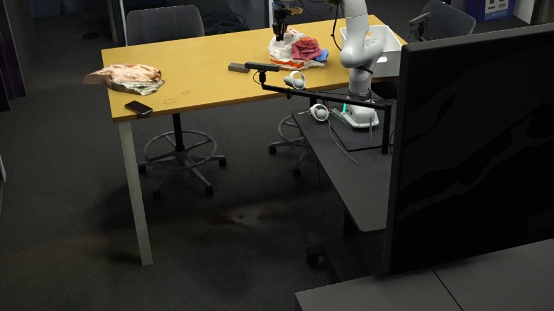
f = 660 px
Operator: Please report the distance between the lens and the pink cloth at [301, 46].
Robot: 377 centimeters.
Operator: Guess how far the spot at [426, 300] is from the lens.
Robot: 263 centimeters.
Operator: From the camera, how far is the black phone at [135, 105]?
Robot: 341 centimeters.
